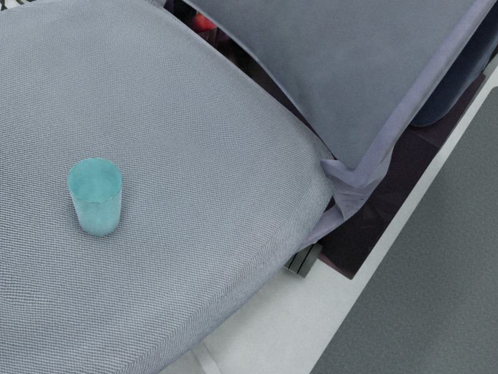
Planning a pinch grasp on the teal cup located at 103,194: how wide is it?
A: 1.7 in
B: 0.9 in
C: 1.2 in
D: 0.6 in
A
How far away from the viewer does the teal cup located at 103,194 sit?
A: 5.8 in
B: 12.1 in
C: 51.9 in
D: 25.0 in
D
